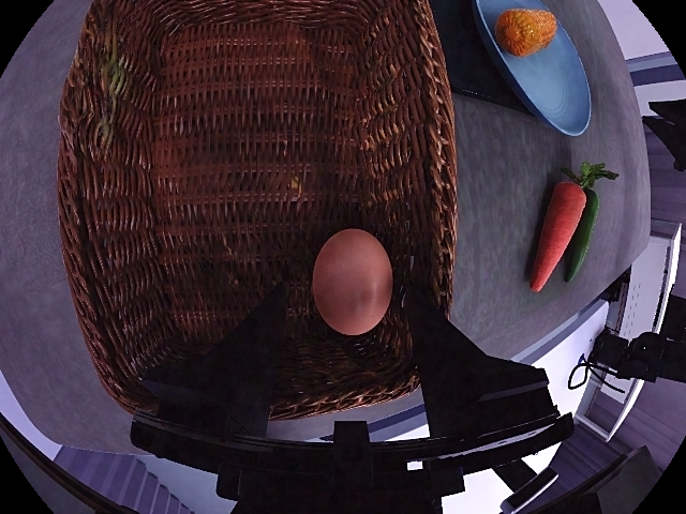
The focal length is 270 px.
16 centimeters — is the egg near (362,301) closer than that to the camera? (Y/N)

Y

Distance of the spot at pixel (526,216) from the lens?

22.4 centimeters

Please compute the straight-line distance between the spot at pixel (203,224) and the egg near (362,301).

10.2 centimeters

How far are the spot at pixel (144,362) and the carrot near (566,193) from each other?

38.0 centimeters

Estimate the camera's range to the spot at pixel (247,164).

14.5 centimeters

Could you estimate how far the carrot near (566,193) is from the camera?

20.0 centimeters

